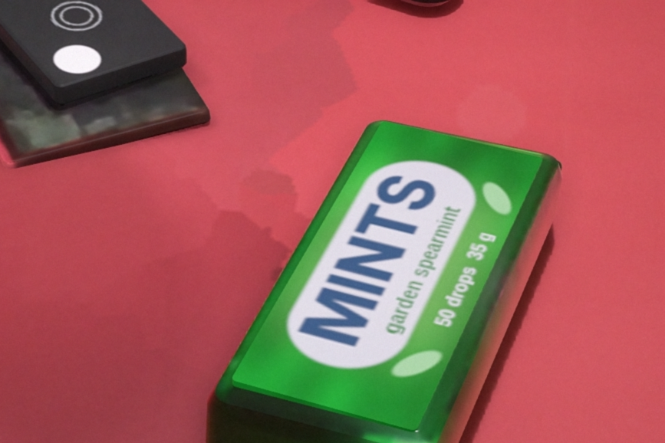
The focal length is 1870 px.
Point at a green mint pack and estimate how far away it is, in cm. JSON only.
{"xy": [394, 299], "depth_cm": 33.7}
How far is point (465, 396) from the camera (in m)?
0.33
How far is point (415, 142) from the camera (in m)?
0.37
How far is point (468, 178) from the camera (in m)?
0.36
